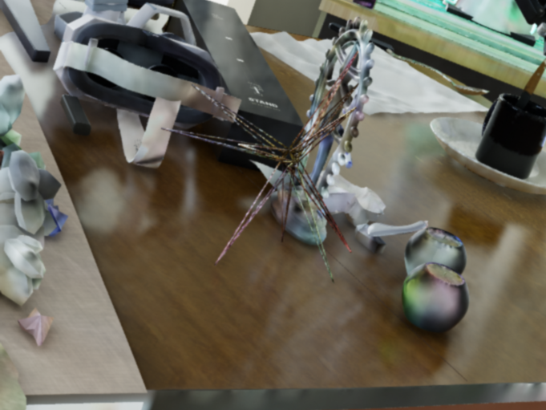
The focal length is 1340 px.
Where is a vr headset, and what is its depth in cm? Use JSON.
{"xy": [90, 44], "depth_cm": 137.4}
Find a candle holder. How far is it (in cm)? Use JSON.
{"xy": [431, 312], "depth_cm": 126.3}
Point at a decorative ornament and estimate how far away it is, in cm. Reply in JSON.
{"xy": [348, 113], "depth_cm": 119.4}
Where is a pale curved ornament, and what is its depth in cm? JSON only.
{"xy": [367, 237], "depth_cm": 143.1}
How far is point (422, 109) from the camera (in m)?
2.03
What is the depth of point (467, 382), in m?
1.21
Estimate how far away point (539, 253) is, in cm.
162.4
